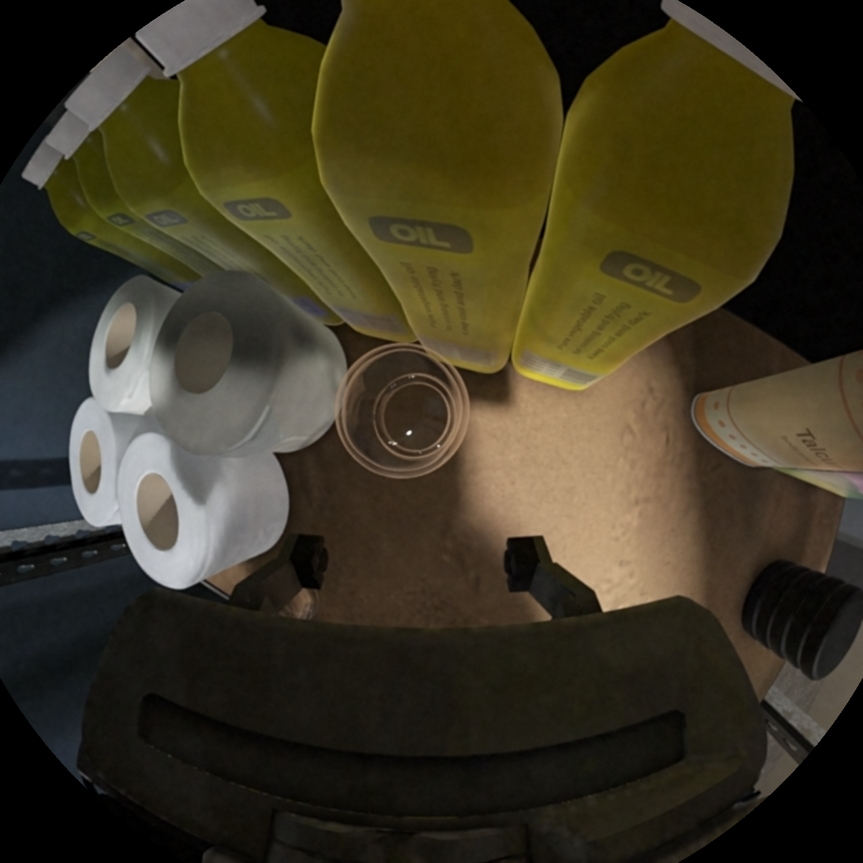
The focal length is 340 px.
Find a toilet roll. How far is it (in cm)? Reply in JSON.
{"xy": [165, 493], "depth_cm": 19.4}
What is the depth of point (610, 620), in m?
0.081
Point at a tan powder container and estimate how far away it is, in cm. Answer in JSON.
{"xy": [734, 419], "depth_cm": 15.7}
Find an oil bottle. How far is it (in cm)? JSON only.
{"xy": [435, 147], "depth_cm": 4.7}
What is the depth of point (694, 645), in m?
0.065
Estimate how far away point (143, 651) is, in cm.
6.1
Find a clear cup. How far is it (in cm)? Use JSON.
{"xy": [411, 429], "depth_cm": 15.2}
